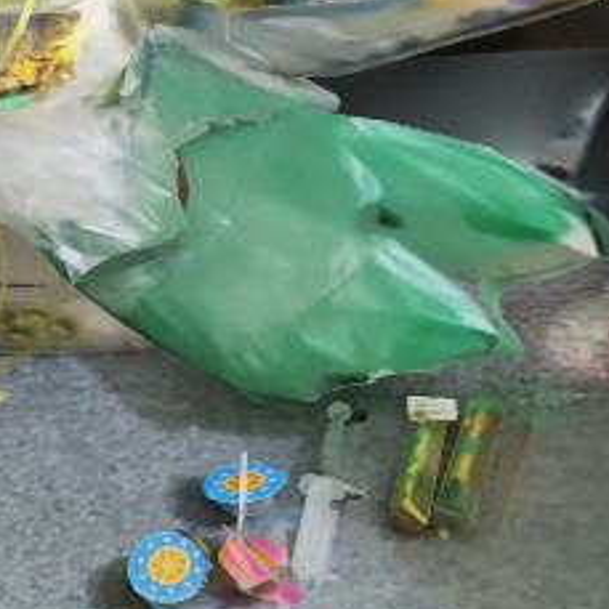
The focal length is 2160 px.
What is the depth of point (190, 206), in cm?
147.7
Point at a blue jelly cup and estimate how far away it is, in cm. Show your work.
Location: (182, 557)
Endpoints: (128, 566), (209, 566)
Size in the image = 209 - 128 = 81 px
Actual size: about 5.3 cm
Depth = focal length * actual size / size in the image = 2160 * 5.3 / 81 = 141.3 cm
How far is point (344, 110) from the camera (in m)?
1.57
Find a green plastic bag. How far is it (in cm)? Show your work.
Location: (418, 277)
Endpoints: (323, 395), (378, 119)
Size in the image = sqrt((378 - 323)^2 + (395 - 119)^2) = 281 px
Actual size: about 19.4 cm
Depth = focal length * actual size / size in the image = 2160 * 19.4 / 281 = 149.1 cm
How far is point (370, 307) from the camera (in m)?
1.46
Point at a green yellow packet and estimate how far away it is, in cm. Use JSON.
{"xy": [421, 480], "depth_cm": 146.7}
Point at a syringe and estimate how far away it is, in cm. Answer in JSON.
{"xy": [336, 490], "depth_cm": 148.0}
